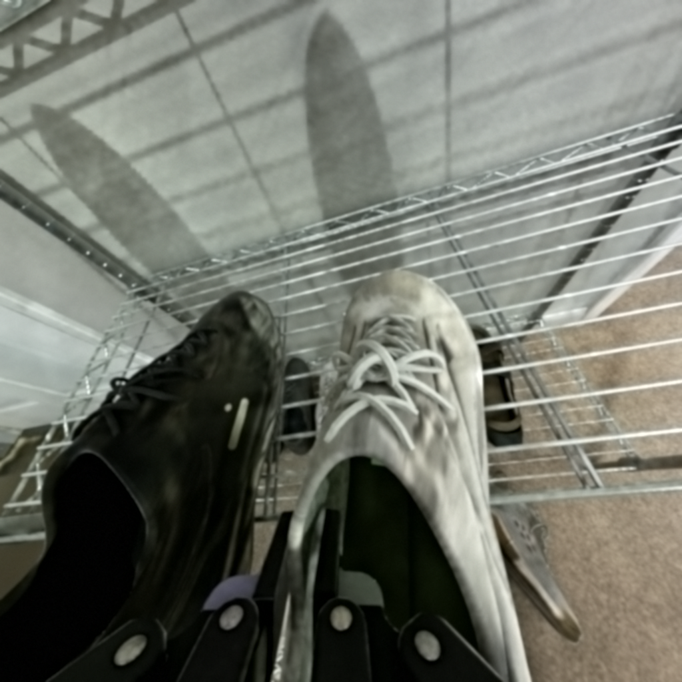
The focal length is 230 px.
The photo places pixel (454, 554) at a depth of 0.065 m.
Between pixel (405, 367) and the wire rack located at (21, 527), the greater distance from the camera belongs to the wire rack located at (21, 527).
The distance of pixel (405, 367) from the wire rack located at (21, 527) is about 0.456 m.
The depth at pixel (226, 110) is 0.277 m.
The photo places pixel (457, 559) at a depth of 0.065 m.
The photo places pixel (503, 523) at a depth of 0.499 m.
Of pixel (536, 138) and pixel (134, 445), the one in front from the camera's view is pixel (134, 445).
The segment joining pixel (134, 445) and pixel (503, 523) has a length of 0.686 m.
